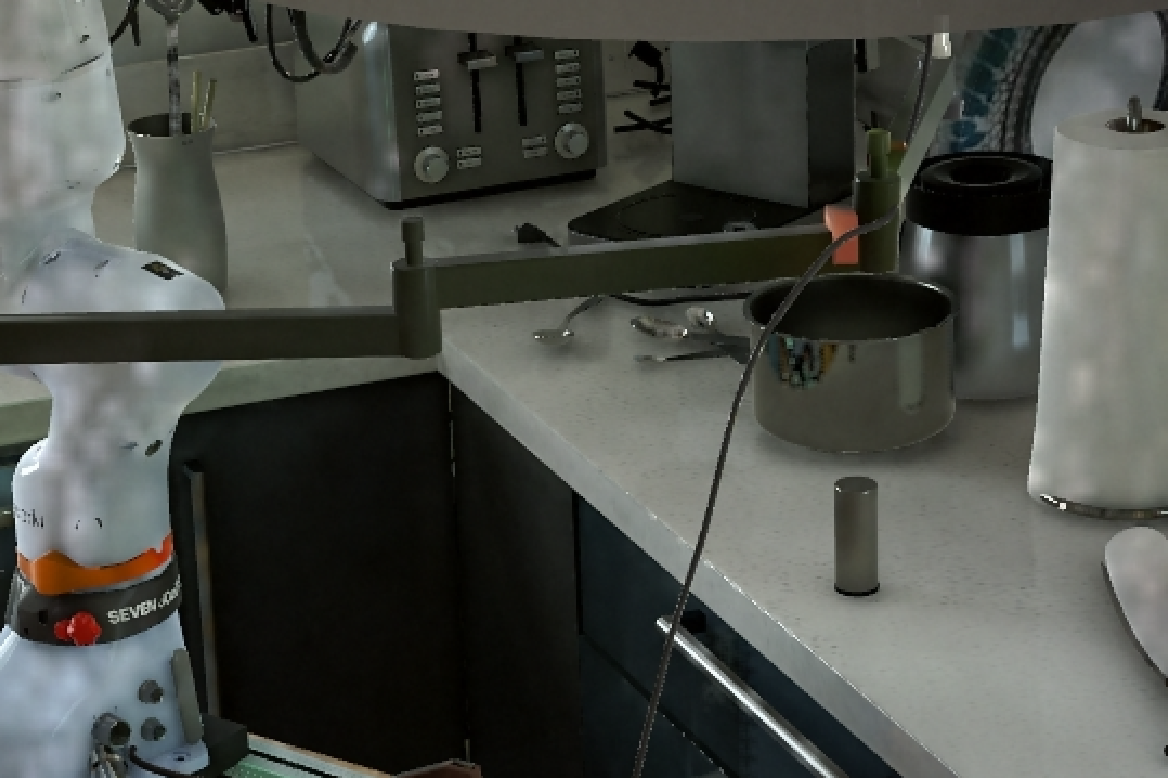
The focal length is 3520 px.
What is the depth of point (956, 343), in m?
2.875
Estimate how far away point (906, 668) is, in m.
2.416
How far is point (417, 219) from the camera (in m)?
1.942
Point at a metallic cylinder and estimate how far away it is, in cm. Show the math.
Position in the image: (863, 547)
Edges: (857, 476), (857, 595)
Size in pixels = 595 − 476 = 119 px
True size ≈ 8.6 cm
Depth = focal length × true size / size in pixels = 3520 × 8.6 / 119 = 254.4 cm
